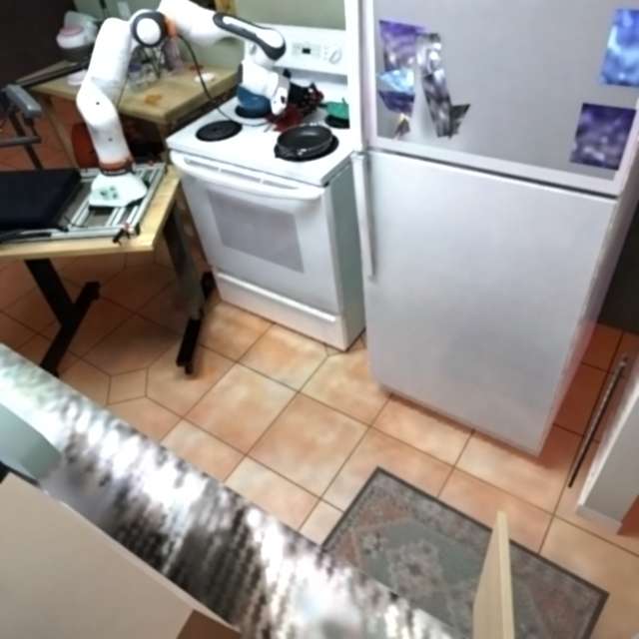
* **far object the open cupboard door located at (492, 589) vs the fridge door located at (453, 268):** The fridge door
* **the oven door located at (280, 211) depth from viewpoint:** 2.01 m
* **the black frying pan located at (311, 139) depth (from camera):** 1.96 m
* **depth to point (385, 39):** 1.23 m
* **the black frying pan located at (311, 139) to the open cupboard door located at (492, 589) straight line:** 1.54 m
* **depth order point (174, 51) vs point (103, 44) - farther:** Point (174, 51)
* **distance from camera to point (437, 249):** 1.53 m
